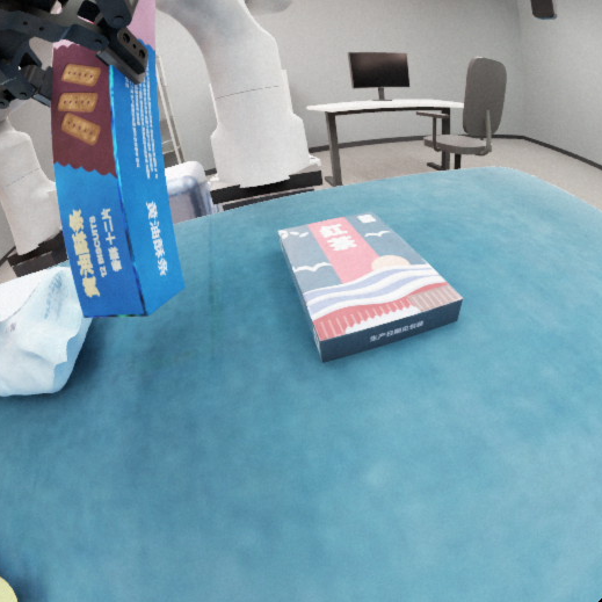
Work out how far the spot at pixel (197, 194) is from the camera's viewpoint. (Unit: meters) Use a full sentence.
Answer: The spot at pixel (197, 194) appears at a camera distance of 0.541 metres.
please estimate depth for the pale blue wipe pack at (26, 311)
(Unit: meters) Use a full sentence.
Answer: In camera coordinates, the pale blue wipe pack at (26, 311) has a depth of 0.161 metres.
Say how far the spot at pixel (197, 194) is from the pale blue wipe pack at (26, 311). (Unit: meters) Use a full sentence.
Answer: The spot at pixel (197, 194) and the pale blue wipe pack at (26, 311) are 0.438 metres apart.
Can you tell how far the spot at pixel (575, 239) is from the camera (meters)? Use a full sentence.
Answer: In camera coordinates, the spot at pixel (575, 239) has a depth of 0.238 metres.
i need the depth for the spot at pixel (96, 298)
(Unit: meters) Use a full sentence.
Answer: The depth at the spot at pixel (96, 298) is 0.147 metres.
what depth is the spot at pixel (549, 492) at
(Unit: meters) Use a full sentence.
Answer: As far as I can tell, the spot at pixel (549, 492) is 0.088 metres from the camera.
Depth reading at the spot at pixel (74, 440) (meters)? Use a full sentence.
Answer: In this image, the depth of the spot at pixel (74, 440) is roughly 0.142 metres.
